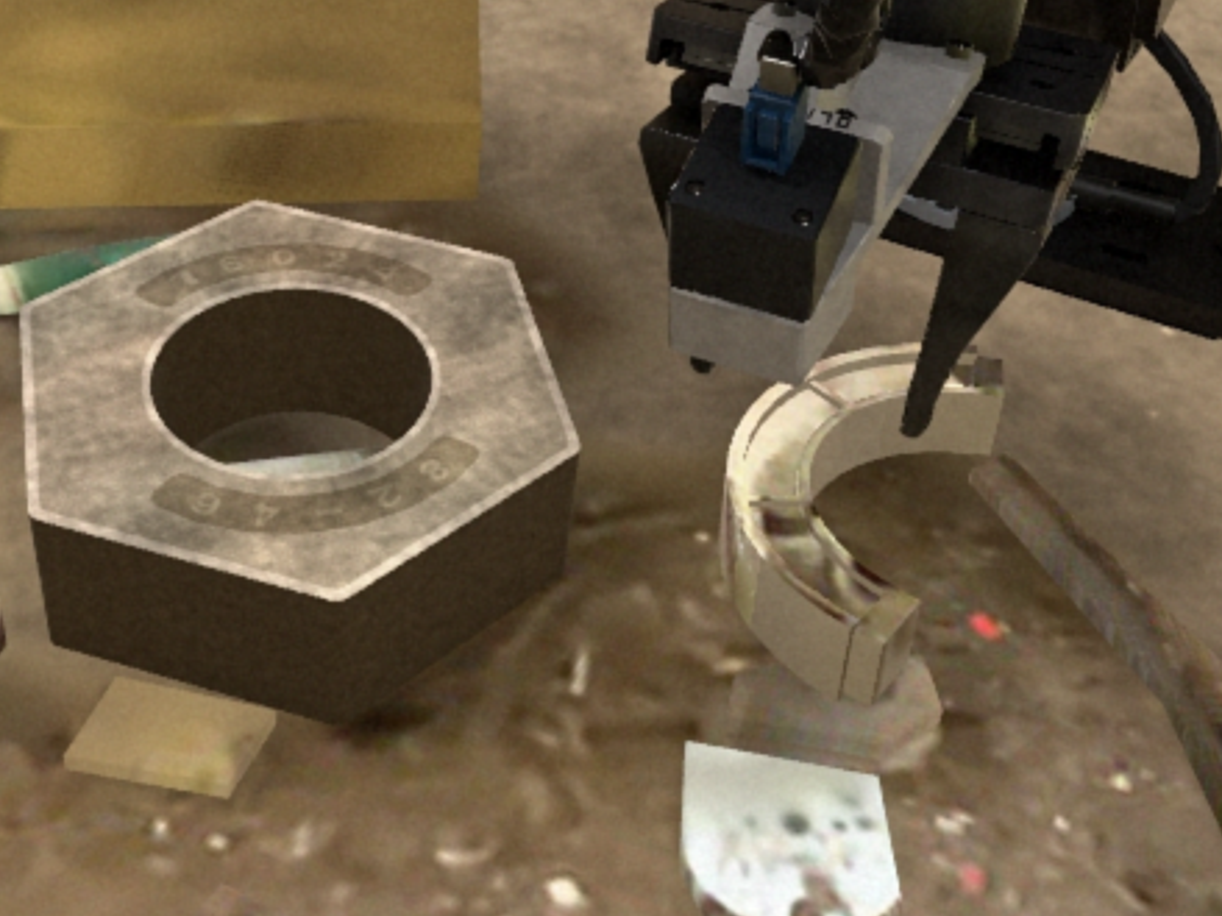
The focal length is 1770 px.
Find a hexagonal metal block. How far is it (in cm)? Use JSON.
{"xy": [182, 368], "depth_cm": 46.2}
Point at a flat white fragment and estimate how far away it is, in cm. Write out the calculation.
Location: (825, 875)
Edges: (682, 834), (896, 873)
Size in the image = sqrt((896 - 682)^2 + (873 - 834)^2) = 218 px
Actual size: about 4.8 cm
Depth = focal length * actual size / size in the image = 1770 * 4.8 / 218 = 39.0 cm
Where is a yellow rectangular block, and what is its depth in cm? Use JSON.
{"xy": [240, 96], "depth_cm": 56.2}
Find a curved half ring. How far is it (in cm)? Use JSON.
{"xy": [775, 588], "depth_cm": 42.2}
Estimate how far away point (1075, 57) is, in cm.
41.6
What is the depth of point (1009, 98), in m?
0.38
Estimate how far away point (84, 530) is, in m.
0.40
